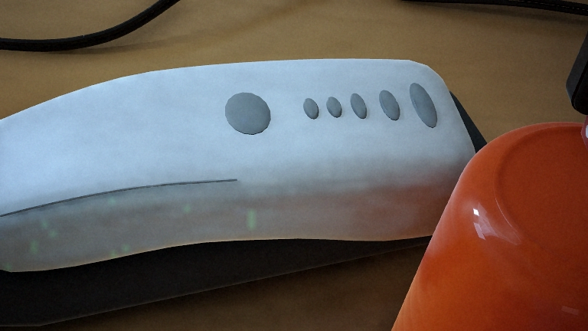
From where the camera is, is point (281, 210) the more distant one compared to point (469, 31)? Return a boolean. false
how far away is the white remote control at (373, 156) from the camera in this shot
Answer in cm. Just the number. 25.6
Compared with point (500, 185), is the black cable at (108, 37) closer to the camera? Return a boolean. false
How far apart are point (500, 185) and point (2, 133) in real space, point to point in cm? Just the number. 13.1
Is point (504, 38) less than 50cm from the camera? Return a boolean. true
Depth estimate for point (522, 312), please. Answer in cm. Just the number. 20.1
